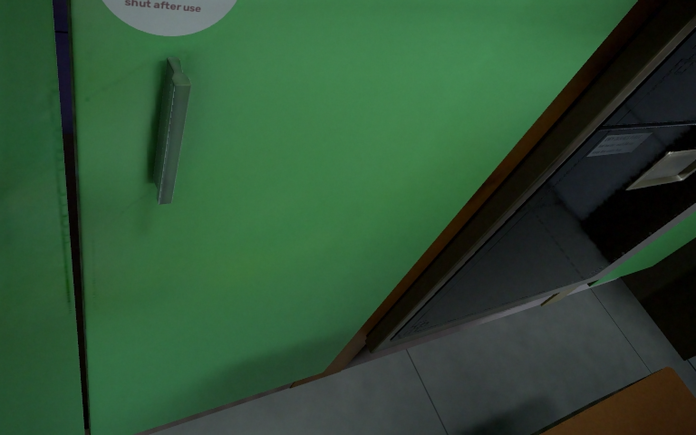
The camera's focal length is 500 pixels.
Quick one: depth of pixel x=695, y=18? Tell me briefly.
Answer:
The camera sees pixel x=695, y=18 at a depth of 13.5 inches.
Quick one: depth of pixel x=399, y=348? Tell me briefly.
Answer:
The camera sees pixel x=399, y=348 at a depth of 36.8 inches.
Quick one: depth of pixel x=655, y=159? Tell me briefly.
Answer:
The camera sees pixel x=655, y=159 at a depth of 21.9 inches.
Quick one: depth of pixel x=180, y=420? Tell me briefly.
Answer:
The camera sees pixel x=180, y=420 at a depth of 28.7 inches.
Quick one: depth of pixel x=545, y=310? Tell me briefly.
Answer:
The camera sees pixel x=545, y=310 at a depth of 46.0 inches.
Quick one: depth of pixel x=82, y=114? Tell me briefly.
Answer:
The camera sees pixel x=82, y=114 at a depth of 8.5 inches.
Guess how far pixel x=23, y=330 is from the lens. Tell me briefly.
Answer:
Seen from the camera, pixel x=23, y=330 lies at a depth of 12.8 inches.
